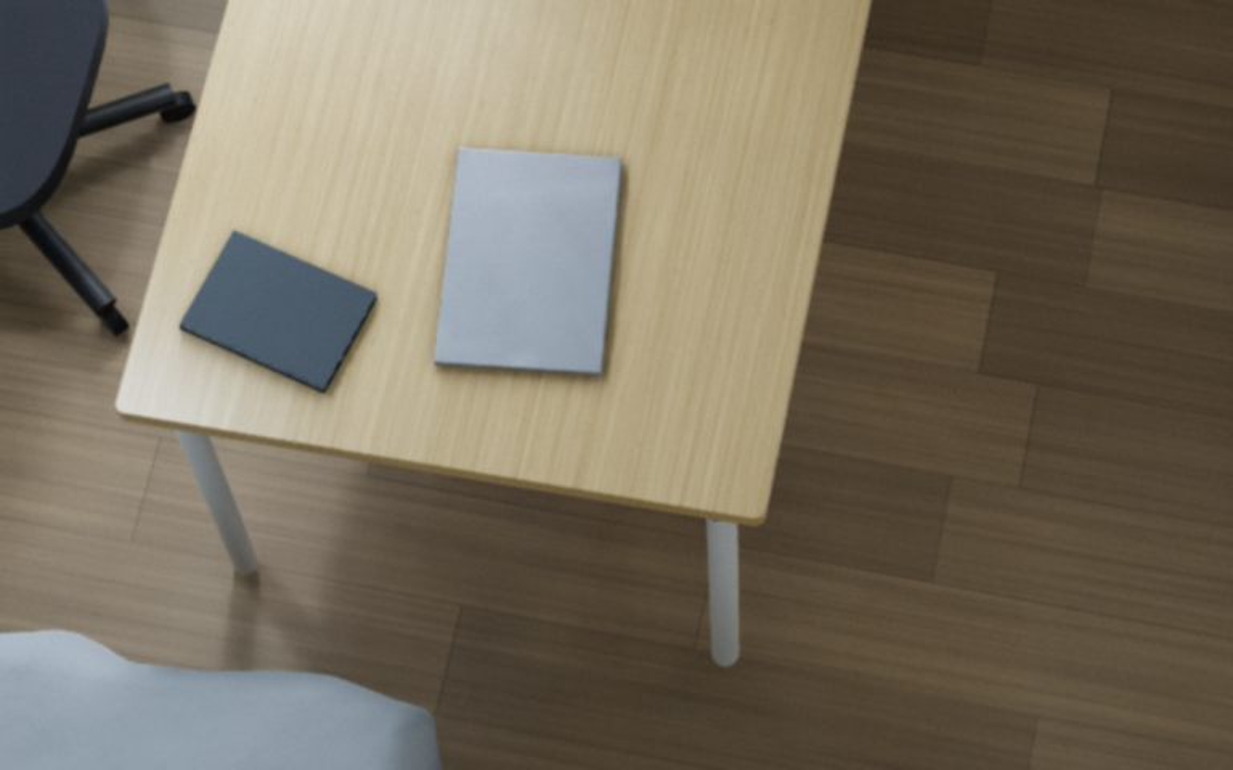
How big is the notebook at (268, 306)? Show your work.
Physical size: about 21.2 cm
Endpoints: (205, 278), (351, 343)
Apparent size = sqrt((351 - 205)^2 + (343 - 278)^2) = 160 px
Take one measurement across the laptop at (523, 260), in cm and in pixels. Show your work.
Physical size: about 21.4 cm
Endpoints: (446, 253), (611, 269)
Apparent size = sqrt((611 - 446)^2 + (269 - 253)^2) = 166 px
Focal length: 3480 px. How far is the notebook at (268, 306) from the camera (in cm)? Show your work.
Distance from the camera = focal length * physical size / apparent size = 3480 * 21.2 / 160 = 461.1 cm
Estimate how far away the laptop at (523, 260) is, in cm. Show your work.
Distance from the camera = focal length * physical size / apparent size = 3480 * 21.4 / 166 = 448.6 cm
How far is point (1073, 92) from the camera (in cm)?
536.6
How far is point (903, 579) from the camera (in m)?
5.08
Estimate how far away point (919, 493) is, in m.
5.13
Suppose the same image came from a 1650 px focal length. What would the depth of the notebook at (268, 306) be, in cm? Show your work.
Distance from the camera = focal length * physical size / apparent size = 1650 * 21.2 / 160 = 218.6 cm
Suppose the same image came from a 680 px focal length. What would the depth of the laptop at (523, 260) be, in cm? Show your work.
Distance from the camera = focal length * physical size / apparent size = 680 * 21.4 / 166 = 87.7 cm
